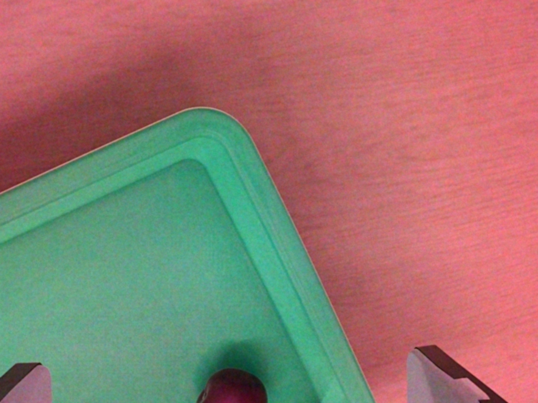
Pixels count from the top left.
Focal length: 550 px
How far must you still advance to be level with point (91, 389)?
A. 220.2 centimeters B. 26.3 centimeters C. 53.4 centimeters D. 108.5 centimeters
B. 26.3 centimeters
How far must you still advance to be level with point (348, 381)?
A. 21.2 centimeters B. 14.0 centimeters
B. 14.0 centimeters
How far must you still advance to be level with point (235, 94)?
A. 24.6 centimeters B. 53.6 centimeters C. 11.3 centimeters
A. 24.6 centimeters
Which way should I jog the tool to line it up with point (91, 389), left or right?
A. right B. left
B. left
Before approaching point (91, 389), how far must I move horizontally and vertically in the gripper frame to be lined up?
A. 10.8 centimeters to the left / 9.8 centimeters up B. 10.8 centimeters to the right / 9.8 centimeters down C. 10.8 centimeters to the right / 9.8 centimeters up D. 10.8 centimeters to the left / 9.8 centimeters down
D. 10.8 centimeters to the left / 9.8 centimeters down
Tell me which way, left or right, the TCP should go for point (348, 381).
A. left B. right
B. right
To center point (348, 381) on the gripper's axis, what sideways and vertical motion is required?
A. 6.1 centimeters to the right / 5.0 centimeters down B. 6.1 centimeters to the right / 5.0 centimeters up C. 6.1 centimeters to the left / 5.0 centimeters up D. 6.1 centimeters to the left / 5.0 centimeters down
A. 6.1 centimeters to the right / 5.0 centimeters down
